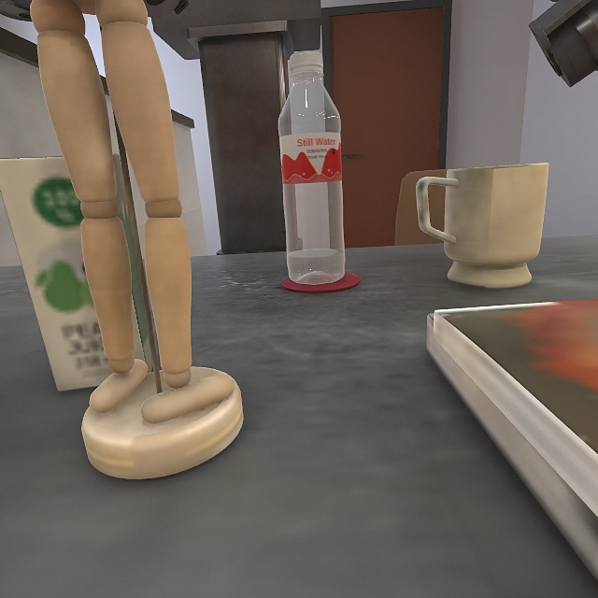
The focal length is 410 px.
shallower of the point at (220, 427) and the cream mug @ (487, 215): The point at (220, 427)
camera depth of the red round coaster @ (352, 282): 42.6 centimeters
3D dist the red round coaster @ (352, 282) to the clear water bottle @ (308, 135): 15.1 centimeters
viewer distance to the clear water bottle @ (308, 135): 37.8 centimeters
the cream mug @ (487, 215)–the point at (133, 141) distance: 31.6 centimeters
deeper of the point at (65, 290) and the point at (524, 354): The point at (65, 290)
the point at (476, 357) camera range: 16.1 centimeters
